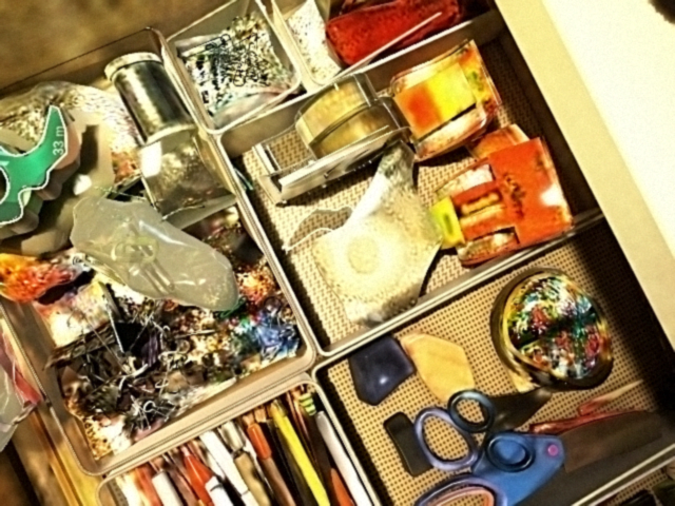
If I'm looking through this camera, how far away is the orange package at pixel 479,202? Round it. -> approx. 38 cm
Answer this for the image: pixel 434,178 closer to the camera than the white pen at pixel 361,493? Return a boolean. -> false
camera to pixel 373,230 distance pls
Round it. -> approx. 40 cm
Estimate the distance that separates the orange package at pixel 479,202 and the clear tape dispenser at pixel 331,149. Round it. -> approx. 9 cm
